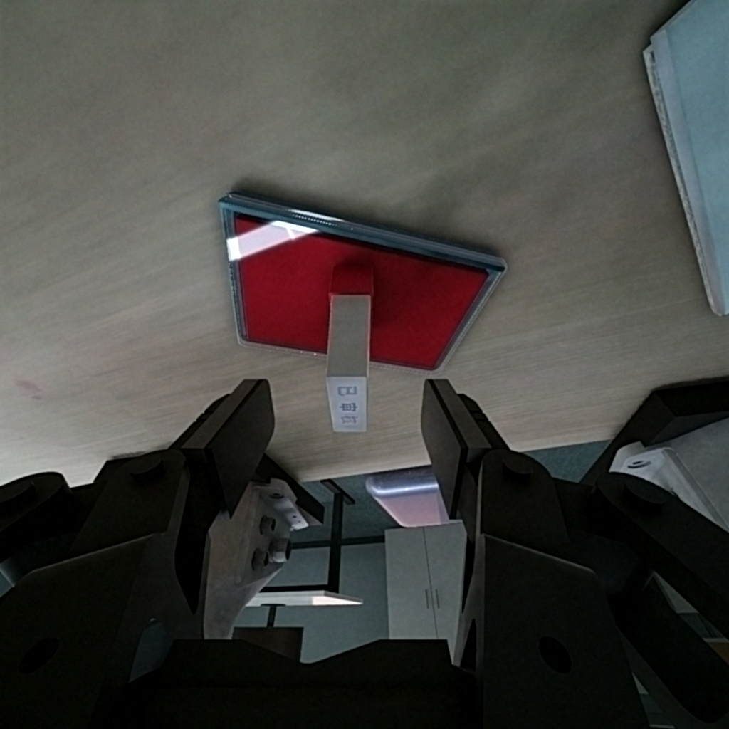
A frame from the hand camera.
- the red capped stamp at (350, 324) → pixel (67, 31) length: 12.1 cm
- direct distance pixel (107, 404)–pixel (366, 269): 24.2 cm
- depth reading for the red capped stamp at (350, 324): 10.2 cm
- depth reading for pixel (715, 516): 18.9 cm
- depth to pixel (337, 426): 10.6 cm
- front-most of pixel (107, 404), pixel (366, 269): Pixel (366, 269)
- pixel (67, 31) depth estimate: 8.5 cm
